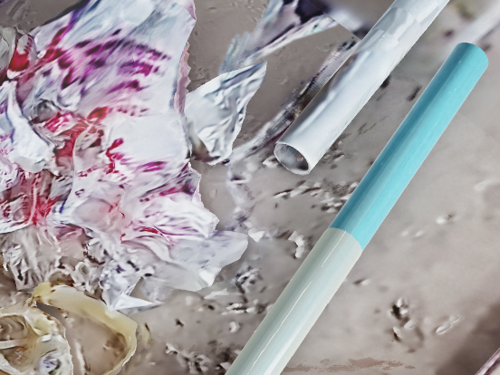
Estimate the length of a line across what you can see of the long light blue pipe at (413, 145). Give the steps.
True size ≈ 7.9 cm
Endpoints: (394, 132), (427, 154)
Size in pixels = √((427 - 394)² + (154 - 132)²) = 40 px
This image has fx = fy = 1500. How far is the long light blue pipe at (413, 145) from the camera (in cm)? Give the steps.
Depth = focal length × true size / size in pixels = 1500 × 7.9 / 40 = 296.2 cm
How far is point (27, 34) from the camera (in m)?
2.940
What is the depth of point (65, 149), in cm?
293.1
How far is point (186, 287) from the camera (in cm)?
287.6
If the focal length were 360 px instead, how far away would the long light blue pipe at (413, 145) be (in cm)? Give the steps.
Depth = focal length × true size / size in pixels = 360 × 7.9 / 40 = 71.1 cm
